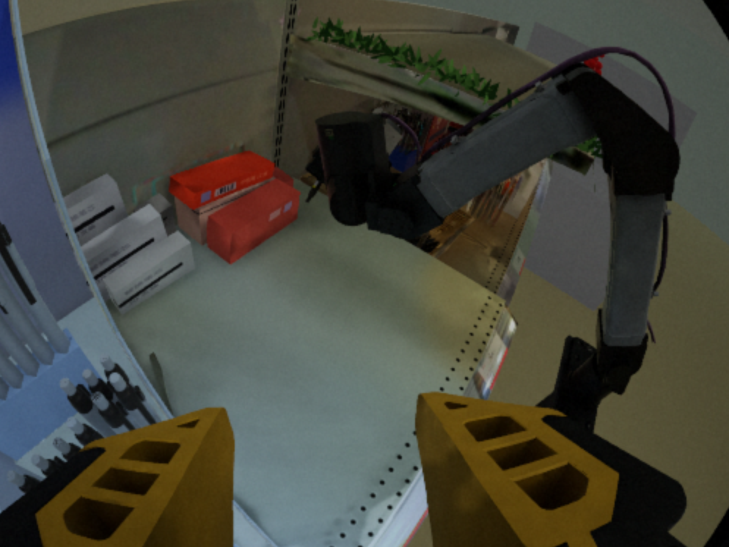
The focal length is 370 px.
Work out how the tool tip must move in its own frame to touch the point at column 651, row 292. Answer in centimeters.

Go 36.9 centimeters right, 7.9 centimeters down and 17.2 centimeters forward.

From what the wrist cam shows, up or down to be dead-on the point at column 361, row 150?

Head up to aim at the point at column 361, row 150.

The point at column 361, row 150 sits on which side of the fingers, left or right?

Right for the point at column 361, row 150.

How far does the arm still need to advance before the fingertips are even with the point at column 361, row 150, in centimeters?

It's 32.1 centimeters.

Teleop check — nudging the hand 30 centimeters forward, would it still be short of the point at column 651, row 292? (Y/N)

N.

